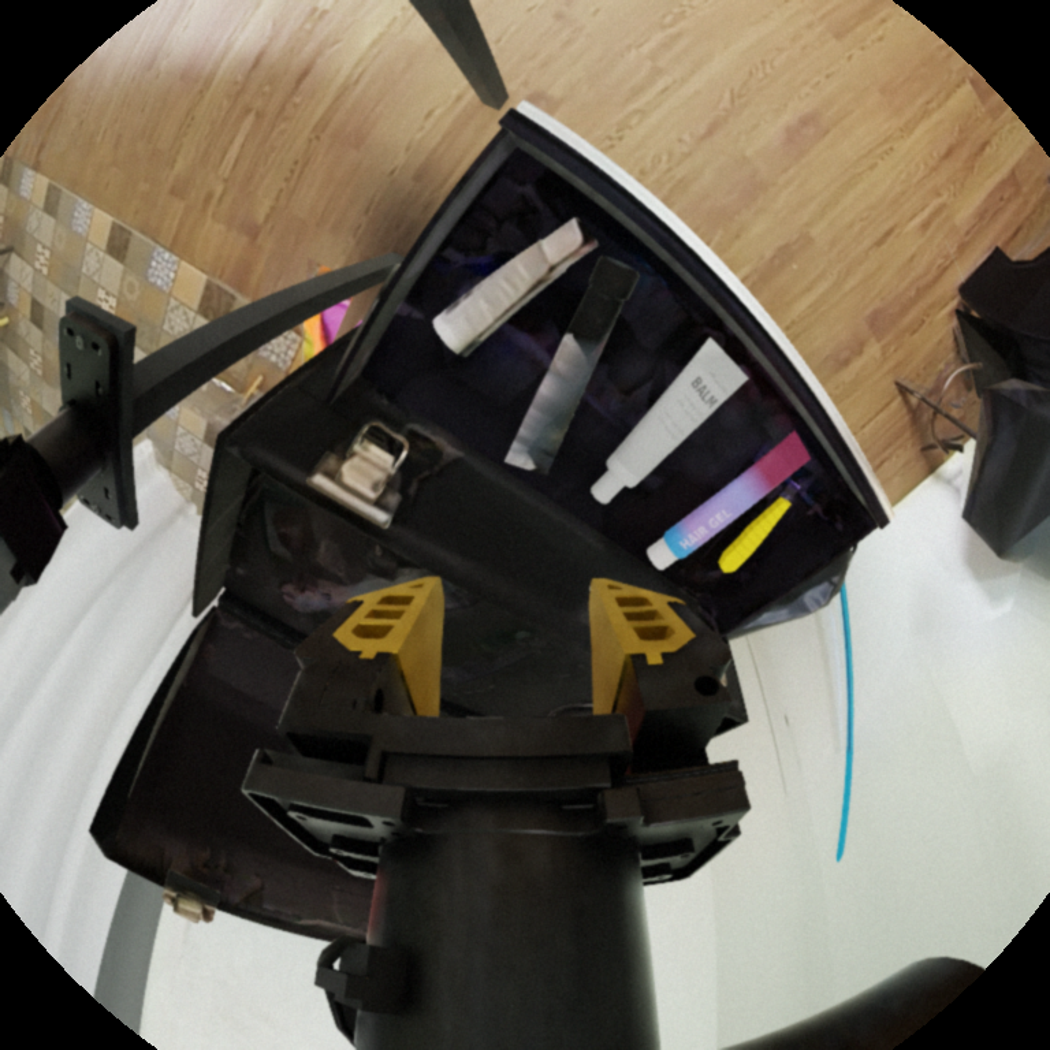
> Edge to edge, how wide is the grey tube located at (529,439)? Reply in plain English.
To grasp the grey tube located at (529,439), the gripper must open about 0.027m.
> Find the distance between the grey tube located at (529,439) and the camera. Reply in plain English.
The depth of the grey tube located at (529,439) is 0.311m.
